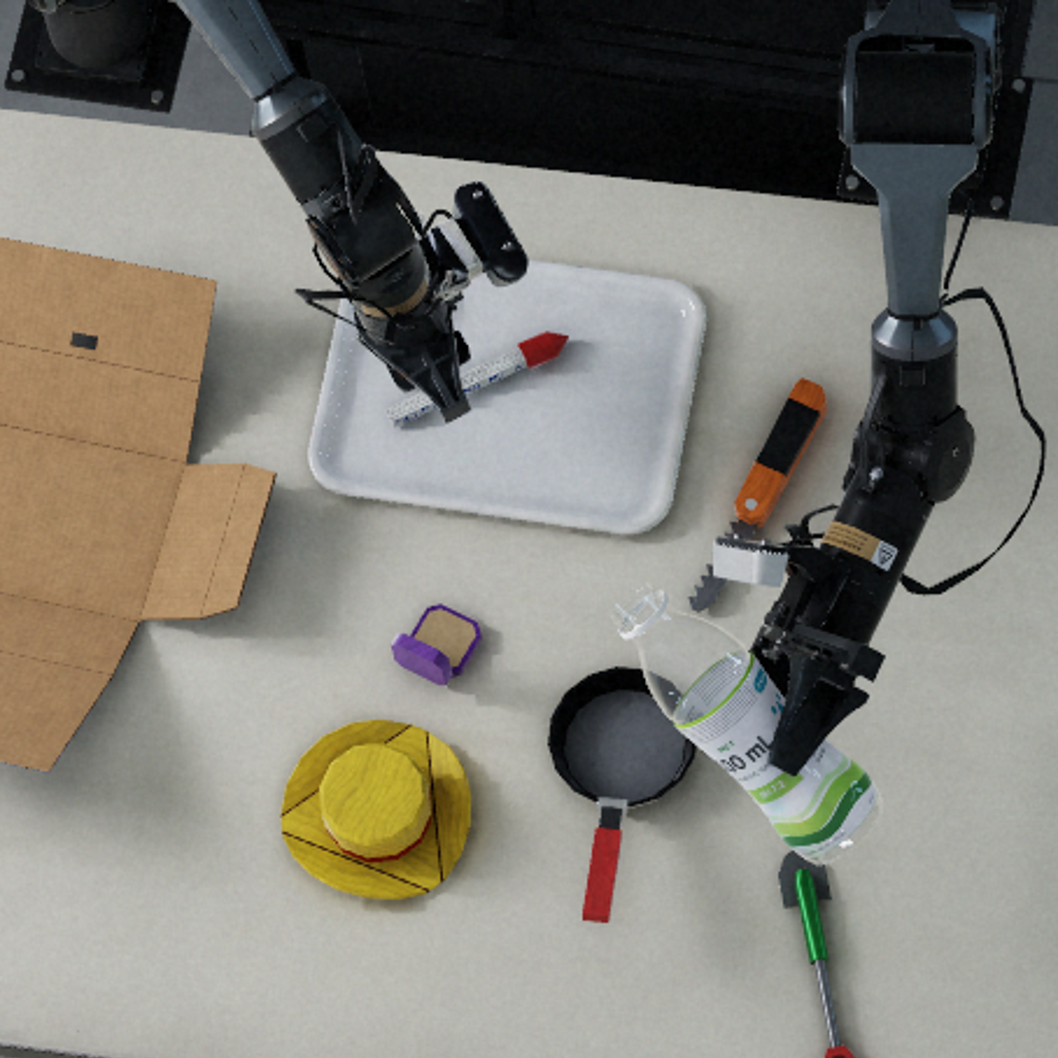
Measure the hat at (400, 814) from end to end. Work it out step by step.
Physical size ≈ 13.3 cm
Edge pixels: (286, 782), (468, 834)
Size in pixels = √((468 − 286)² + (834 − 782)²) = 189 px
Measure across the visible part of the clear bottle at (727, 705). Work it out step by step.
Physical size ≈ 22.5 cm
Edge pixels: (623, 596), (859, 842)
Size in pixels = √((859 − 623)² + (842 − 596)²) = 341 px
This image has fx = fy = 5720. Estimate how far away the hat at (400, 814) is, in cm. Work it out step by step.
Distance = focal length × physical size ÷ size in pixels = 5720 × 13.3 ÷ 189 = 402.5 cm
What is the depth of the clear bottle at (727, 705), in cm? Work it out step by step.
Distance = focal length × physical size ÷ size in pixels = 5720 × 22.5 ÷ 341 = 377.4 cm
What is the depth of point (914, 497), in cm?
376.8
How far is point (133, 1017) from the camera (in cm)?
389.8
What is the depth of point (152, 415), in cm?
404.3
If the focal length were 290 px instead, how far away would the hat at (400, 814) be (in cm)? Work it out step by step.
Distance = focal length × physical size ÷ size in pixels = 290 × 13.3 ÷ 189 = 20.4 cm
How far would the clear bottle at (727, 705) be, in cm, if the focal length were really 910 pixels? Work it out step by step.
Distance = focal length × physical size ÷ size in pixels = 910 × 22.5 ÷ 341 = 60.0 cm
